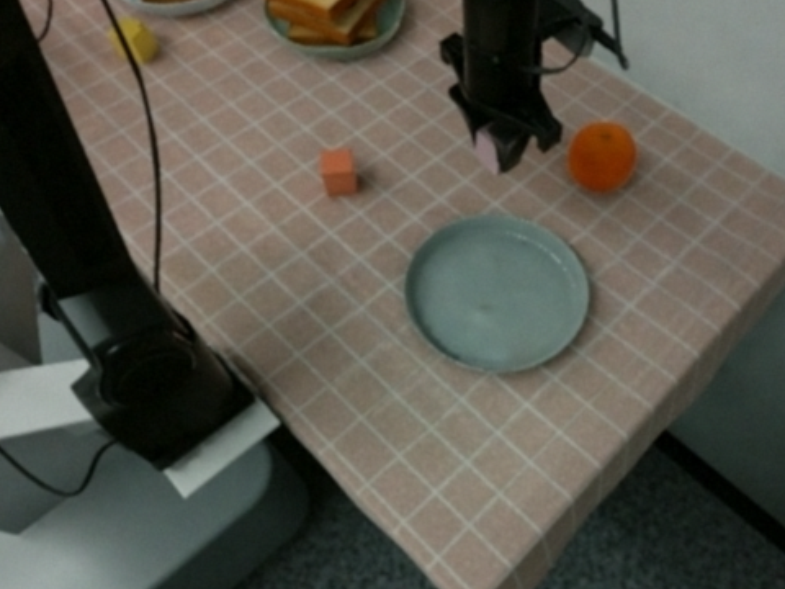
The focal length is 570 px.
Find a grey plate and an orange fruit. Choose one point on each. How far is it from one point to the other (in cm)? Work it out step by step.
Grey plate: at (512, 300), depth ≈ 57.0 cm
Orange fruit: at (612, 148), depth ≈ 59.7 cm
Gap in the image plane ≈ 19.5 cm
Depth gap = 59.7 - 57.0 = 2.7 cm
Total distance = √(gap in the image plane² + depth gap²) = √(19.5² + 2.7²) = 19.7 cm
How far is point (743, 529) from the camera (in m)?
1.22
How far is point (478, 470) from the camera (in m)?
0.50
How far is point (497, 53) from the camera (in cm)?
42.7
